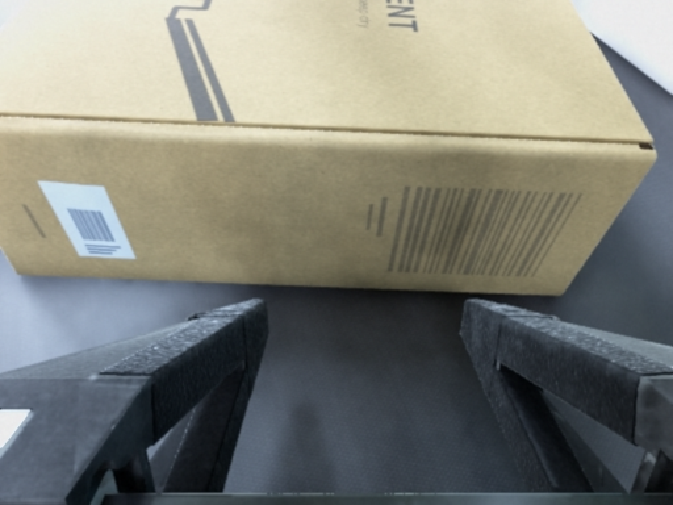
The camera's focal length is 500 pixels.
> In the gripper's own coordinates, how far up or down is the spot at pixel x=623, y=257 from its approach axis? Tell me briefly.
It's 1.3 cm down in the gripper's frame.
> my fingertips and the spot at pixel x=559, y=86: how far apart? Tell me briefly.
9.1 cm from the fingertips.
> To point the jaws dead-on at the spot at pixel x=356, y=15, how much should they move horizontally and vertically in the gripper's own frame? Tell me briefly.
0.1 cm left and 7.6 cm up.
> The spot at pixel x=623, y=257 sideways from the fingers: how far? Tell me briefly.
I'd say 10.9 cm right.
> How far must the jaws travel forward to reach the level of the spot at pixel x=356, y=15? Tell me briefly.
Approx. 7.5 cm.
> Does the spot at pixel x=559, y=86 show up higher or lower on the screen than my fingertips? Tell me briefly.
In the image, the spot at pixel x=559, y=86 appears higher than the fingertips.
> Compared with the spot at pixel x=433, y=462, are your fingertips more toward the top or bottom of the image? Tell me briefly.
The fingertips are nearer the top of the image than the spot at pixel x=433, y=462.
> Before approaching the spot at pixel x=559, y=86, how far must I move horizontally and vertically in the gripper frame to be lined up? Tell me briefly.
It's 6.0 cm right and 5.6 cm up.
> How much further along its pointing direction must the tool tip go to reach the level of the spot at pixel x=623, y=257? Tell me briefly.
6.4 cm or so.
